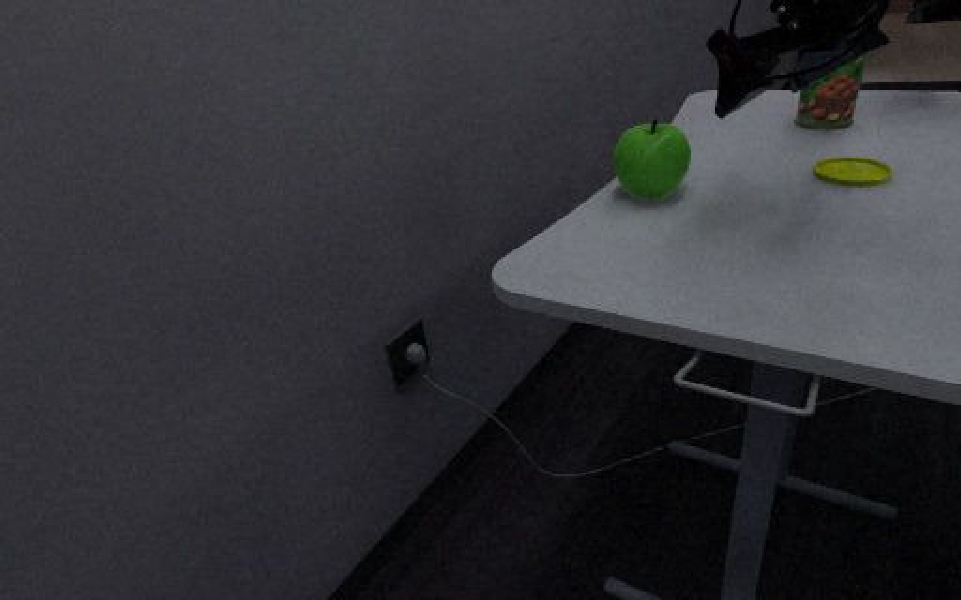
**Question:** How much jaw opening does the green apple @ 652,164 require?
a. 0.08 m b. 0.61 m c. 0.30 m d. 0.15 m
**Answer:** a. 0.08 m

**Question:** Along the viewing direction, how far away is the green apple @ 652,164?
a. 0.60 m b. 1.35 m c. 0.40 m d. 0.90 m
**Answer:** a. 0.60 m

